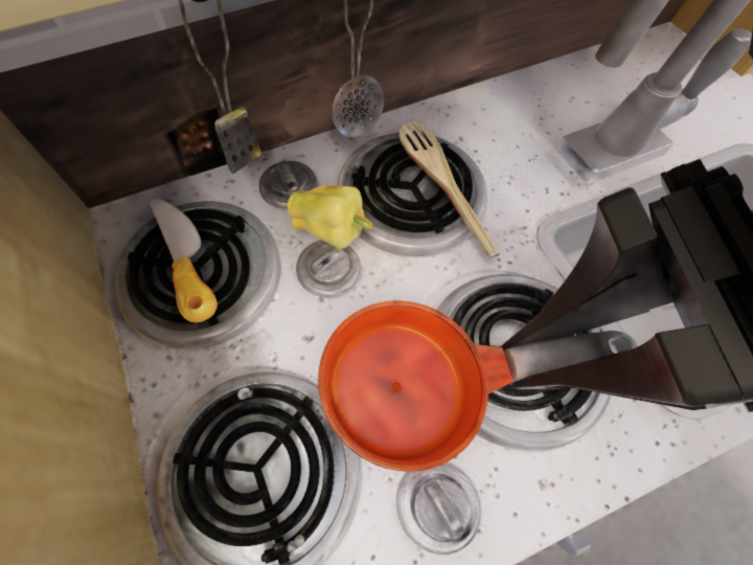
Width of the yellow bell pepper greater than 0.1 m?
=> no
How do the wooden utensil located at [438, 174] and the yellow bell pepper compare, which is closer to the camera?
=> the yellow bell pepper
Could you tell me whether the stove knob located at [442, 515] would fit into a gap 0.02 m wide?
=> no
